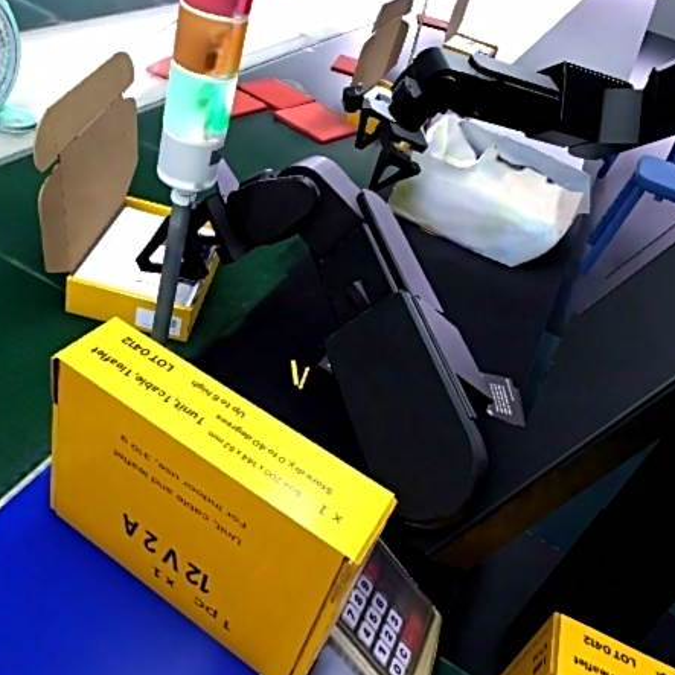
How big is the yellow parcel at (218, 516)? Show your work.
Real span ≈ 20.1 cm
Opposite edges: (53, 411), (347, 598)
Span in the image = sqrt((347 - 53)^2 + (598 - 411)^2) = 348 px
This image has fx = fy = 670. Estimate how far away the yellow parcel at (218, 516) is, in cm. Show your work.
Distance = focal length * real span / span in the image = 670 * 20.1 / 348 = 38.7 cm
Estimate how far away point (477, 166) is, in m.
1.086
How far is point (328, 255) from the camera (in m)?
0.634
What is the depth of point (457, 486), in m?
0.419
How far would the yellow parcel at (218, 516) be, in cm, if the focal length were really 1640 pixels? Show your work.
Distance = focal length * real span / span in the image = 1640 * 20.1 / 348 = 94.7 cm
